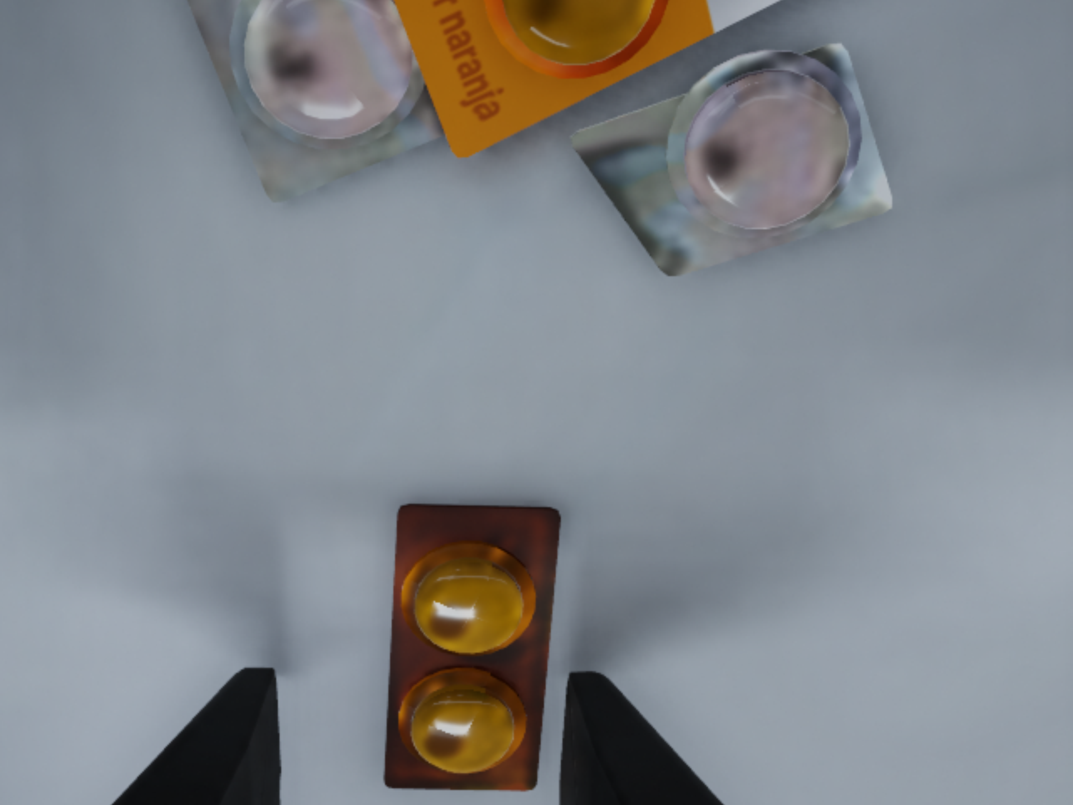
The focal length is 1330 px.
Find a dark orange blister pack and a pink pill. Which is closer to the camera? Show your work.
Dark orange blister pack: at (492, 735), depth ≈ 12.1 cm
Pink pill: at (787, 158), depth ≈ 9.6 cm
Comparison: 9.6 < 12.1
Closer to the camera: pink pill
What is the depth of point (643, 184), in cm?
10.0
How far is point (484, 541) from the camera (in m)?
0.115
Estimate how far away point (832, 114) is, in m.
0.095
